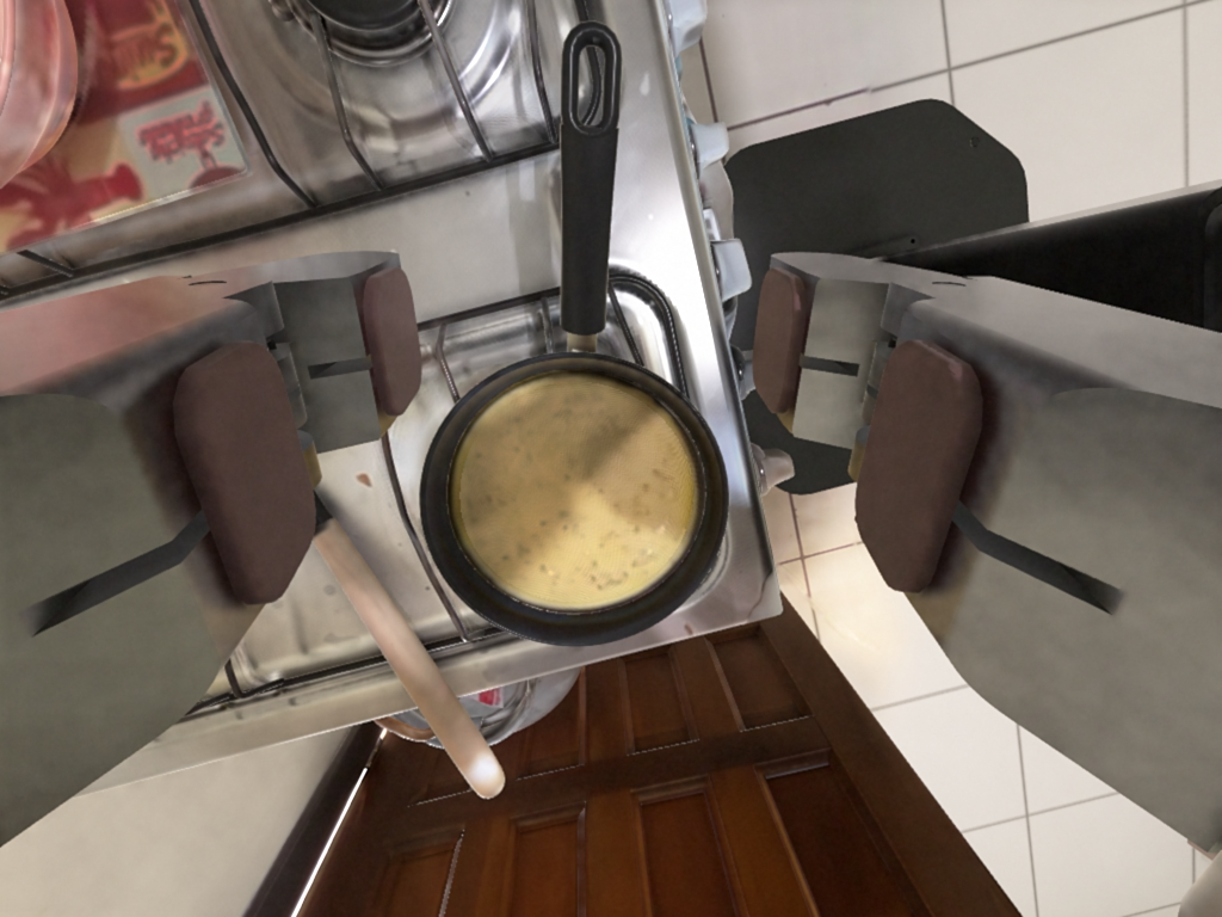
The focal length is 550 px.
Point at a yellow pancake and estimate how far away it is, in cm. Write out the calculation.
Location: (623, 494)
Opposite edges: (486, 403), (664, 581)
Size in pixels = √((664 − 486)² + (581 − 403)²) = 252 px
Actual size ≈ 12.2 cm
Distance = focal length × actual size / size in pixels = 550 × 12.2 / 252 = 26.6 cm
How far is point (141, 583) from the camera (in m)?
0.051
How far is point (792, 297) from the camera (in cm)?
11.1
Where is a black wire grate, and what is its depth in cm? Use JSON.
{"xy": [495, 160], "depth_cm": 26.5}
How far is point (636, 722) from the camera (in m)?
0.891
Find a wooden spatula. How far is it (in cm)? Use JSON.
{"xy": [386, 631], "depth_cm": 30.5}
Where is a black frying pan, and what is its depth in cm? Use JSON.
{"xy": [592, 159], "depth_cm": 18.3}
